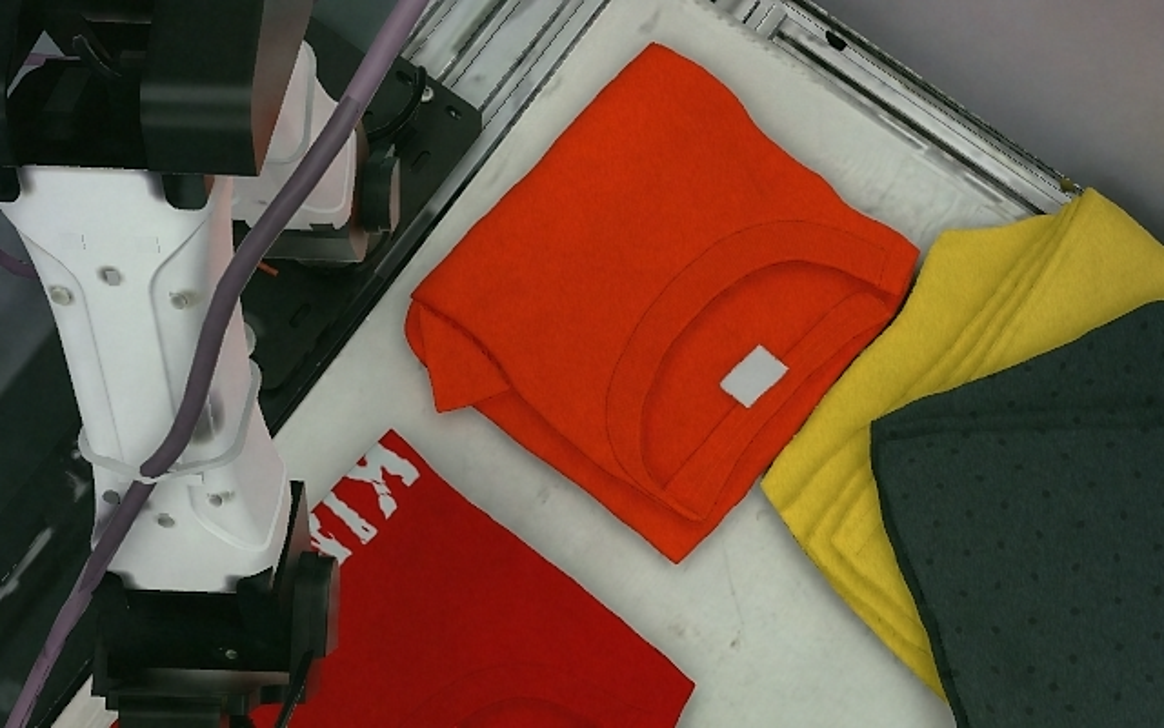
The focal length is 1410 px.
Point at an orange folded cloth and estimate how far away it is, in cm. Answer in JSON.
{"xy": [644, 212], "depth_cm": 79.9}
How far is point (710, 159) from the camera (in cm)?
80.6
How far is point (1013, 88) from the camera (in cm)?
82.1
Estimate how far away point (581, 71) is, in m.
0.830
